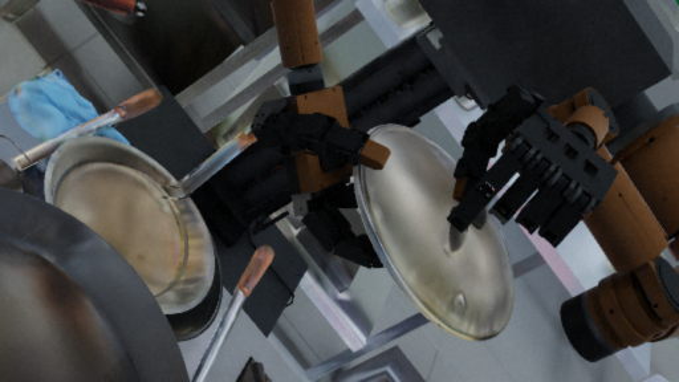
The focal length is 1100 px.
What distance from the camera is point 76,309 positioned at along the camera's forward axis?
1.086 metres

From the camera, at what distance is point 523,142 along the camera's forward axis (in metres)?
1.247

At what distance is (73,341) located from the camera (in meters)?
1.064

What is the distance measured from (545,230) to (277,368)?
21.37 inches

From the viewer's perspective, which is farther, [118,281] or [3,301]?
[118,281]

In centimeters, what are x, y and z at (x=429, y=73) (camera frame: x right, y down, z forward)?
(17.0, -22.3, 208.2)

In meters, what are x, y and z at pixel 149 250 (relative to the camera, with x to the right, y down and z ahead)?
(-0.241, 0.075, 1.391)

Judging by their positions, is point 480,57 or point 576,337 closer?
point 576,337

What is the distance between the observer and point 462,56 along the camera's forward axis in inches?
70.12

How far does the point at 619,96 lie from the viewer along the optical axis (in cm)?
173.9

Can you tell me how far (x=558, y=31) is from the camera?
171.9 cm

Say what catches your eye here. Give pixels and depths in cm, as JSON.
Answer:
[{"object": "steel ladle", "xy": [259, 260], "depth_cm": 170.5}, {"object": "skimmer", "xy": [120, 202], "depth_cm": 139.0}, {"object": "long-handled utensil", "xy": [121, 113], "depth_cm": 158.3}, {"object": "blue cloth", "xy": [57, 109], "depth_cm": 146.2}, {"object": "steel colander", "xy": [199, 264], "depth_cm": 139.5}]

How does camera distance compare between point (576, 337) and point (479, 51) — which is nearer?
point (576, 337)

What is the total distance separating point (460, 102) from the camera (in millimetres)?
2557

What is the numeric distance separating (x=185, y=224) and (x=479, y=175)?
0.384 metres

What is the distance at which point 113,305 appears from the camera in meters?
1.121

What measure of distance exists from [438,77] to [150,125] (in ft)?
2.076

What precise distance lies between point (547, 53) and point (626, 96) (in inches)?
5.60
